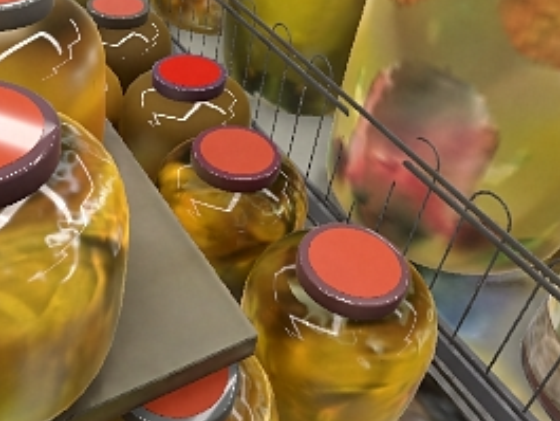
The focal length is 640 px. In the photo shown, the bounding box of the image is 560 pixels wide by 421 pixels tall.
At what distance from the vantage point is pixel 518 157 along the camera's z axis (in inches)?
20.69

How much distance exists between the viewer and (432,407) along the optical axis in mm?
531

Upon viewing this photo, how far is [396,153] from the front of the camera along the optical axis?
22.39 inches

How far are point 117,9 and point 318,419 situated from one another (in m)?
0.45

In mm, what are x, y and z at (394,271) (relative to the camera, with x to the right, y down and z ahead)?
(70, 36, 435)

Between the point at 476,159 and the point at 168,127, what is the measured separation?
0.25m

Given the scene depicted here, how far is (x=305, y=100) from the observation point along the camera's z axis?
78.5 centimetres

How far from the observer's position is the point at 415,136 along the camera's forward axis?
549mm

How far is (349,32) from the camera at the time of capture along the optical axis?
72.7 centimetres

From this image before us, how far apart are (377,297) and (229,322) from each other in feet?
0.34

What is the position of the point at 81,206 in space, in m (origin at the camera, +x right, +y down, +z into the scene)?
(-0.078, -0.002, 0.244)

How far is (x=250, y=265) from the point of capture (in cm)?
50.0

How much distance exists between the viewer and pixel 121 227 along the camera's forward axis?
0.872ft

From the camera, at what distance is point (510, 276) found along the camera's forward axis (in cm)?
66.4

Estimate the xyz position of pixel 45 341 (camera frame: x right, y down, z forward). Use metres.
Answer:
(-0.089, 0.049, 0.241)

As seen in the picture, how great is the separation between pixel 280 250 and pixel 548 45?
0.24m
